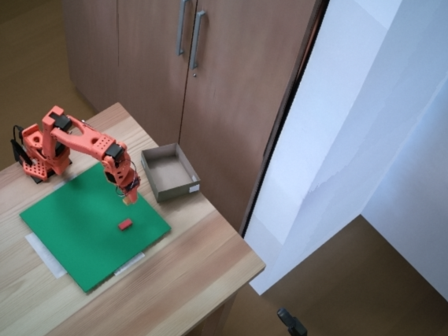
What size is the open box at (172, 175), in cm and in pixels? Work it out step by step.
Physical size: about 13.5 cm
Endpoints: (162, 146), (179, 196)
Size in pixels = sqrt((179 - 162)^2 + (196 - 146)^2) = 53 px
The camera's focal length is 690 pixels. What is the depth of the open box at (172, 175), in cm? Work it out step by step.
Distance = focal length * physical size / size in pixels = 690 * 13.5 / 53 = 175.8 cm
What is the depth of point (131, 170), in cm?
154.2
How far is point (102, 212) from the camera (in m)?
1.667
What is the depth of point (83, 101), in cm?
271.4
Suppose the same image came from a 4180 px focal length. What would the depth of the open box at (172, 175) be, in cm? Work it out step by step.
Distance = focal length * physical size / size in pixels = 4180 * 13.5 / 53 = 1064.7 cm
